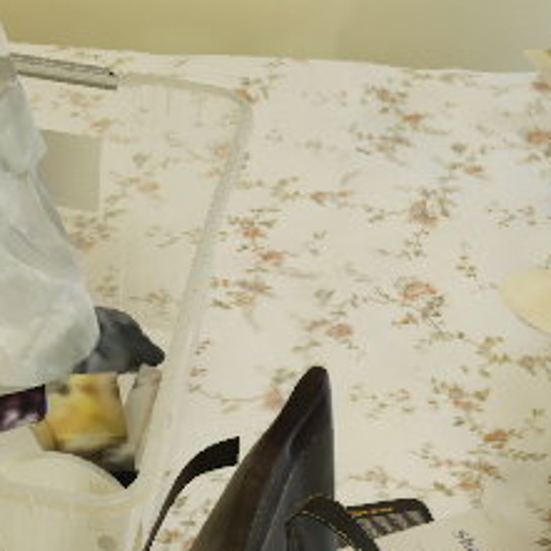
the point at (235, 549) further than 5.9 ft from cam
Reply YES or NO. NO
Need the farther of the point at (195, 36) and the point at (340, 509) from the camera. the point at (195, 36)
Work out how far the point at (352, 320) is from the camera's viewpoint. 6.6 ft
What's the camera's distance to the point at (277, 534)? 4.5 ft
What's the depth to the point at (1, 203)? 5.8 ft
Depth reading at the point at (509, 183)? 7.2 ft
